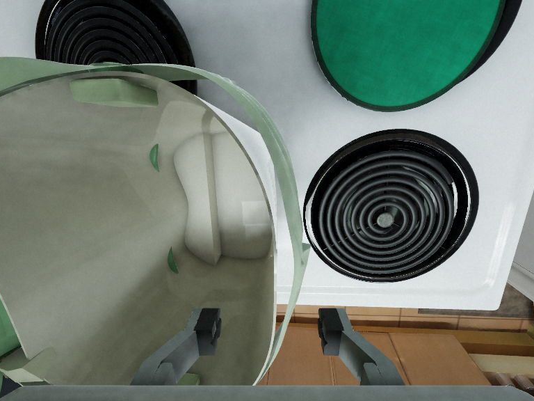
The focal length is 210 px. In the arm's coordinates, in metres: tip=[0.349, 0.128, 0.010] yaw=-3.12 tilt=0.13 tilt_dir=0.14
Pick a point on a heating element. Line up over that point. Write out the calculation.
Heating element: at (382, 221)
Where the gripper would land: (274, 288)
Error right in the image ≈ 0.140 m
Error up in the image ≈ -0.020 m, ignoring height (the point only appears above the landing spot because of the viewpoint)
Image right, in the arm's axes = (cos(yaw), sin(yaw)) = (cos(-3.12), sin(-3.12)) = (-1.000, -0.022)
Image up, in the arm's axes = (-sin(yaw), cos(yaw)) = (0.022, -1.000)
Move = error right × image right + error up × image up = 0.140 × (-1.000, -0.022) + (-0.020) × (0.022, -1.000) = (-0.140, 0.017) m
New position = tip + move = (0.349, 0.128) + (-0.140, 0.017) = (0.209, 0.145) m
Distance to move = √((-0.140)² + 0.017²) = 0.141 m
Already lined up (within 0.02 m)? 0.141 ≥ 0.02, so no
